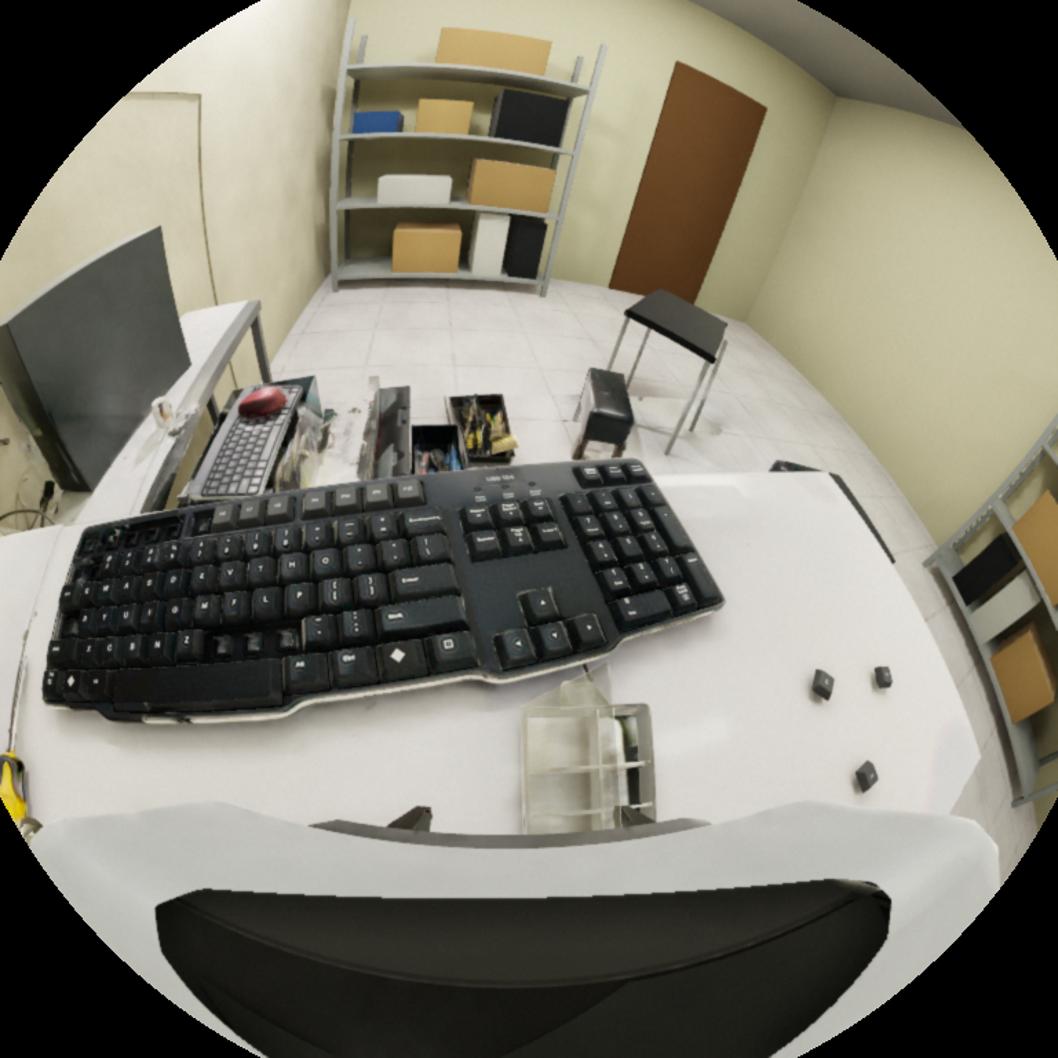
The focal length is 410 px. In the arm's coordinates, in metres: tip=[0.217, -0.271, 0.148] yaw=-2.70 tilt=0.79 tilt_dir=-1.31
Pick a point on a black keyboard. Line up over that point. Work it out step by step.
Black keyboard: at (137, 637)
Where the gripper would land: (503, 811)
Error right in the image ≈ -0.205 m
Error up in the image ≈ 0.046 m
Image right, in the arm's axes = (cos(yaw), sin(yaw)) = (cos(-2.70), sin(-2.70)) = (-0.904, -0.427)
Image up, in the arm's axes = (-sin(yaw), cos(yaw)) = (0.427, -0.904)
Move = error right × image right + error up × image up = -0.205 × (-0.904, -0.427) + 0.046 × (0.427, -0.904) = (0.205, 0.046) m
New position = tip + move = (0.217, -0.271) + (0.205, 0.046) = (0.422, -0.225) m
Length of the move = √(0.205² + 0.046²) = 0.210 m
Lined up before moving (within 0.02 m)? 0.210 ≥ 0.02, so no
